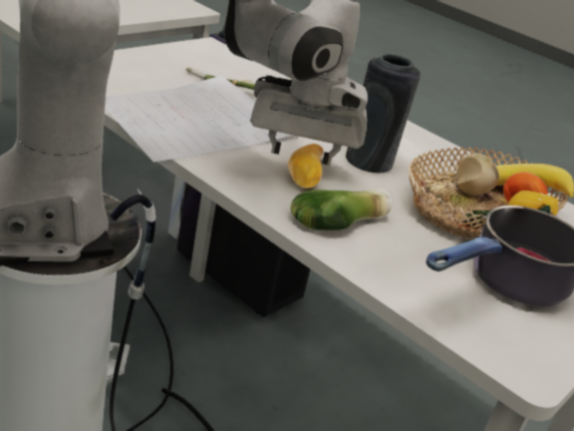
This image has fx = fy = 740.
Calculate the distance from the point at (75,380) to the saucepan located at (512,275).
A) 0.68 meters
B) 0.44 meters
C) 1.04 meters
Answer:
A)
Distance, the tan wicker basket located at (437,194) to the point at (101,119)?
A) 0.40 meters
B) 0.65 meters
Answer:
B)
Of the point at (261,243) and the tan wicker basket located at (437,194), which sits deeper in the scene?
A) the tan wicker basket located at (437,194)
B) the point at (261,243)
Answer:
B)
